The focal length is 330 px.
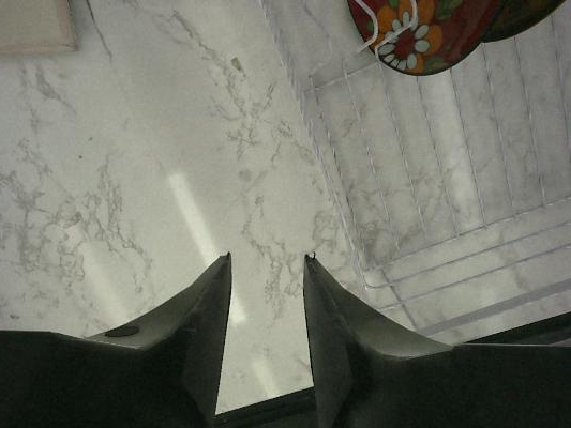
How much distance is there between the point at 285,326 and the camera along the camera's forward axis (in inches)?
15.72

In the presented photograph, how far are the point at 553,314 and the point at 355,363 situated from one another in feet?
1.543

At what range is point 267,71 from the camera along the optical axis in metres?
0.320

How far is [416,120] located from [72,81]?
13.44 inches

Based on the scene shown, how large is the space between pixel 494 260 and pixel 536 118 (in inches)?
6.09

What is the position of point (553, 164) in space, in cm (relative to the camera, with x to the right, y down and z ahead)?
(27.6, -5.2, 36.4)

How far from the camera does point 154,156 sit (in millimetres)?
335

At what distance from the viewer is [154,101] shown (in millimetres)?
321

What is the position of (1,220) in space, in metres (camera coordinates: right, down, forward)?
(-0.311, 0.008, 0.343)

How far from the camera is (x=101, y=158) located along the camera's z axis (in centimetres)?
33.2

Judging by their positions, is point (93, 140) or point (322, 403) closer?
point (322, 403)

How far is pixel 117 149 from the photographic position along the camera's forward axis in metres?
0.331

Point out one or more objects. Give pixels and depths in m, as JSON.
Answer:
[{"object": "white dish rack", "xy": [292, 75], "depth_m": 0.244}]

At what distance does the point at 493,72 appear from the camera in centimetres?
33.5

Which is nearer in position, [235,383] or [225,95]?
[225,95]

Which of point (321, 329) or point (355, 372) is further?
point (321, 329)

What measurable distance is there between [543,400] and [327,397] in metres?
0.072

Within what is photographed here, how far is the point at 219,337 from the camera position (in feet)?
0.374
